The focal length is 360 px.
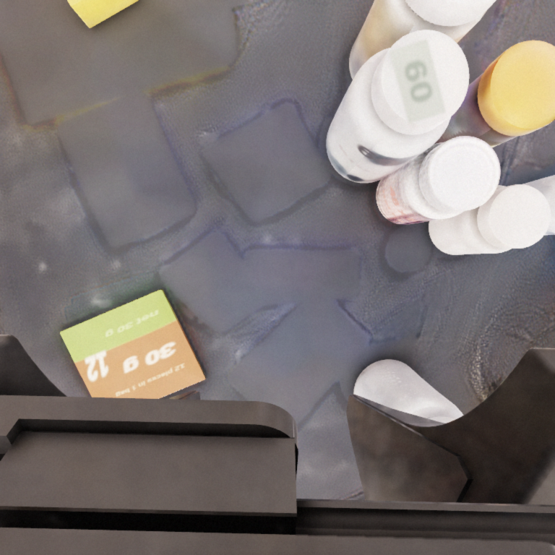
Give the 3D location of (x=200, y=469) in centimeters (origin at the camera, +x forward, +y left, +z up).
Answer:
(3.5, 0.7, -1.9)

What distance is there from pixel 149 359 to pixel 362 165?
194 mm

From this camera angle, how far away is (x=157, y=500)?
0.03 metres

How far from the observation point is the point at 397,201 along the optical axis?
220 millimetres

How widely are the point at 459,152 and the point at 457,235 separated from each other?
0.06m

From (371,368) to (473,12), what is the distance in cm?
20.8

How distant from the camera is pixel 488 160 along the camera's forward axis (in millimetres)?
181

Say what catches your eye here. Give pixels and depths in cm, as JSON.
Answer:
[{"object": "green brown medicine carton", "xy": [130, 344], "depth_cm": 25.6}]

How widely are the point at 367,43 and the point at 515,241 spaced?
0.14 meters

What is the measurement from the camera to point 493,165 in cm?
18.2

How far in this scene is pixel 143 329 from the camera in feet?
0.84

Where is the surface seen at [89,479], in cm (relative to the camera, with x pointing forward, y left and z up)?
(3.4, 1.8, -1.9)

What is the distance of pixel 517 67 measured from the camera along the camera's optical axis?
0.17 metres

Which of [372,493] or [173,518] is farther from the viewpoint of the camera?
[372,493]

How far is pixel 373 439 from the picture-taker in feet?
0.39

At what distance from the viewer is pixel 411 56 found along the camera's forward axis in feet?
0.51

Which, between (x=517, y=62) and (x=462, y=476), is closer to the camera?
(x=462, y=476)

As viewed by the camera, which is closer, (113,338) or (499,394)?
(499,394)
